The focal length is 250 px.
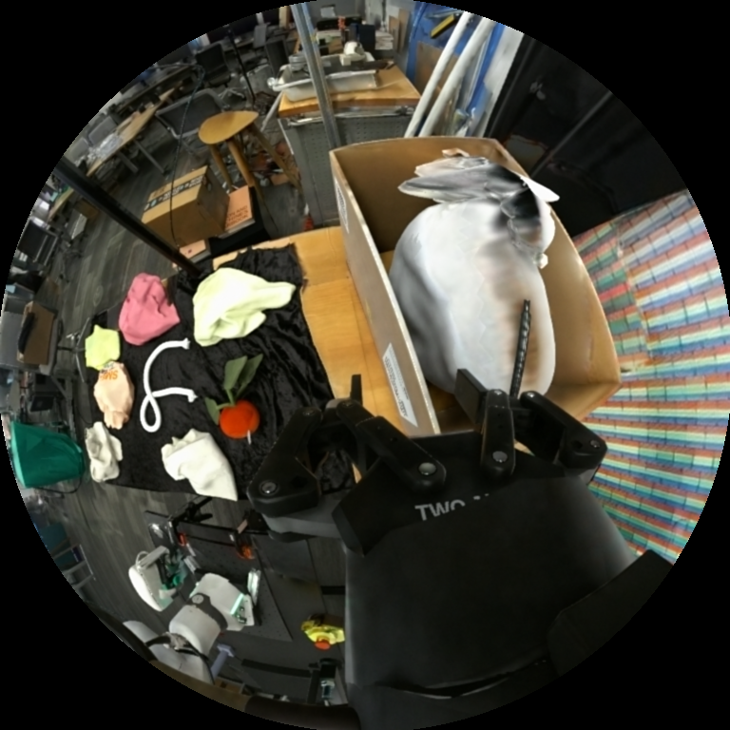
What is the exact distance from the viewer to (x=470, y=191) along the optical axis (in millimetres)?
177

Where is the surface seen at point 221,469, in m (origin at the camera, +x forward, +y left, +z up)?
(0.461, 0.312, -0.227)

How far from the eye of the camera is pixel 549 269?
10.99 inches

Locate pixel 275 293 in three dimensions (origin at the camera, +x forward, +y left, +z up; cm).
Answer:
(49.5, 18.9, 15.1)

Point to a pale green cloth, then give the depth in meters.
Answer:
(222, 302), 0.473 meters

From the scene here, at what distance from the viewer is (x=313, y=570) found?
50.6cm

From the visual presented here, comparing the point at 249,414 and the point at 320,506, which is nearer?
the point at 320,506

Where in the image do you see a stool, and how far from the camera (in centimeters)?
[239,122], 74.2 centimeters

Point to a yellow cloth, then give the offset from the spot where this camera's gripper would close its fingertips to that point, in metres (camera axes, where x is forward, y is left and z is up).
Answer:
(105, 345), offset (0.302, 0.814, 0.070)

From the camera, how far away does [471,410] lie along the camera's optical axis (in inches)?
5.48

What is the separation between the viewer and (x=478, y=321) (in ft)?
0.664

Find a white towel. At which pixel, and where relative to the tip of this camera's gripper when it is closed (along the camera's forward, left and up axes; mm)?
(217,470), offset (284, 353, -219)

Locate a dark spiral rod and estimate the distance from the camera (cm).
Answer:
(525,335), 19.0 cm

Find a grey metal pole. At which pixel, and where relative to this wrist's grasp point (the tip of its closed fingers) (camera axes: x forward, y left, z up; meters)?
[323, 105], offset (0.312, 0.159, 0.814)

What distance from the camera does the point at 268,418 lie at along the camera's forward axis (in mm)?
504

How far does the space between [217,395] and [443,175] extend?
0.577 m

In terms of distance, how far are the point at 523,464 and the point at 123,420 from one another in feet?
2.786

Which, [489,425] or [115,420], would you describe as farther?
[115,420]

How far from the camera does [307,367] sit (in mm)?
512

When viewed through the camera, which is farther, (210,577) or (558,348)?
(210,577)

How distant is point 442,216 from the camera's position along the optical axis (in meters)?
0.197

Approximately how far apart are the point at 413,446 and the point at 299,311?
1.611 feet

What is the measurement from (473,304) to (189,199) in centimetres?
104.0
